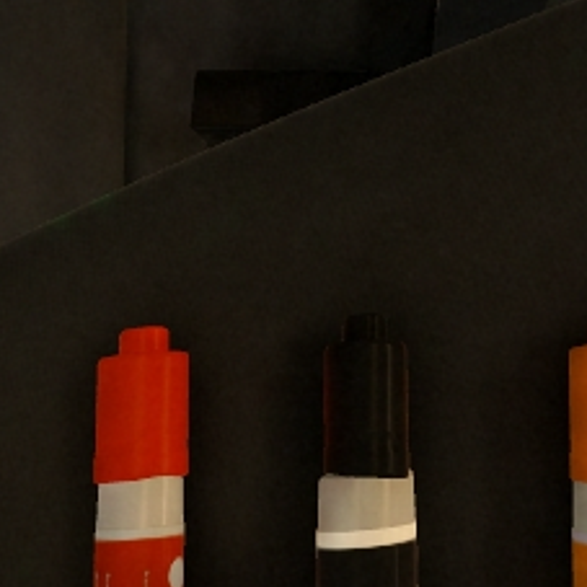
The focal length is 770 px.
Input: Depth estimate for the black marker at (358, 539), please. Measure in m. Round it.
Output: 0.14 m
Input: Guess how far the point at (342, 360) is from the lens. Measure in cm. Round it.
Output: 14 cm
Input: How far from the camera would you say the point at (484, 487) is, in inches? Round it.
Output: 6 in
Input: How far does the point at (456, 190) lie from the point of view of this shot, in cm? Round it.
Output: 16 cm
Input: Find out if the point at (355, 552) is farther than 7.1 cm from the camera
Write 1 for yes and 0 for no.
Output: 1
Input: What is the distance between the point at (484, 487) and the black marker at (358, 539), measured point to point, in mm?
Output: 30 mm
